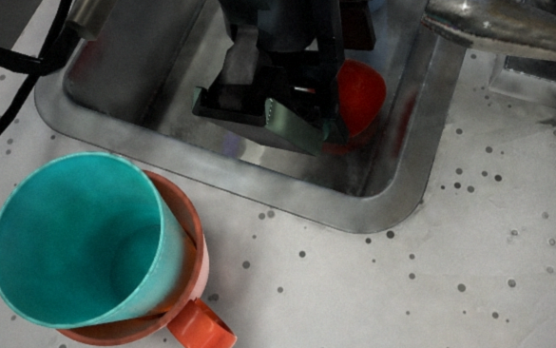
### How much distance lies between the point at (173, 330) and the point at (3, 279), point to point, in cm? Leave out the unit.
5.1

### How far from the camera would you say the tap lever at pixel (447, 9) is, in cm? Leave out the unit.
16.9

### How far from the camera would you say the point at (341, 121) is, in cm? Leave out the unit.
23.9

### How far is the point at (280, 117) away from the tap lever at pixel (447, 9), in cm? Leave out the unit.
7.1

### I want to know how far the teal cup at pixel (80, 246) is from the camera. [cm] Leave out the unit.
17.2

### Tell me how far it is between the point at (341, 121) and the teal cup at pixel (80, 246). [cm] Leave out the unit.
13.3

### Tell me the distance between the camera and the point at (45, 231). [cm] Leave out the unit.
15.3

